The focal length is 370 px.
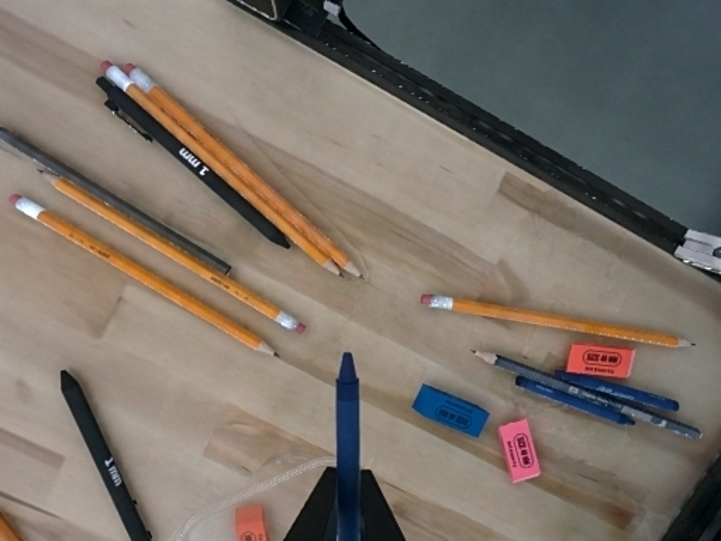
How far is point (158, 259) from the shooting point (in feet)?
0.772

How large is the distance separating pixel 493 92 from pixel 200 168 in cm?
105.8

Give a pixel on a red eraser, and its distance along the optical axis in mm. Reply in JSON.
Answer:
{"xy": [606, 365], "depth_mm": 244}

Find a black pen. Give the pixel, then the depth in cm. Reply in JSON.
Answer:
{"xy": [116, 96], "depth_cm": 21.2}

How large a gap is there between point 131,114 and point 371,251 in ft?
0.535

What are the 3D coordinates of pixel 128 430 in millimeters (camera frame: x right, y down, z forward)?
(-158, 109, 250)

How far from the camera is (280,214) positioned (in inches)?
8.99

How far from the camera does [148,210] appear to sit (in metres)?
0.231

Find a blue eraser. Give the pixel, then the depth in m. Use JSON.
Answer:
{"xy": [451, 406], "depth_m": 0.245}

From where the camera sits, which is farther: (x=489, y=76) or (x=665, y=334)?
(x=489, y=76)

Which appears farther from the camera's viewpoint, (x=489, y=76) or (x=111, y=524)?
(x=489, y=76)

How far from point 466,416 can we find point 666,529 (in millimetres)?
181

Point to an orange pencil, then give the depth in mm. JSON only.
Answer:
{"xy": [261, 305], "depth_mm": 233}

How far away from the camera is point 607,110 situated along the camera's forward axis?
3.492 feet

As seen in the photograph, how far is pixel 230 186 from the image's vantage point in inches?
8.81

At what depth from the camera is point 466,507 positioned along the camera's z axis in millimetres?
264

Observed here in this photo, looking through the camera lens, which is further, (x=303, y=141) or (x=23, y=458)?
(x=23, y=458)

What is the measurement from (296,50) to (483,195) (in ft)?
0.478

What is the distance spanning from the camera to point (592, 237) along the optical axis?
240 millimetres

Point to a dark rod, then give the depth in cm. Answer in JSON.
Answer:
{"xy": [189, 250], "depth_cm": 22.8}

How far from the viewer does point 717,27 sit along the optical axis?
1.042m

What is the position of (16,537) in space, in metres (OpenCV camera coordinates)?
(-0.238, 0.184, 0.253)
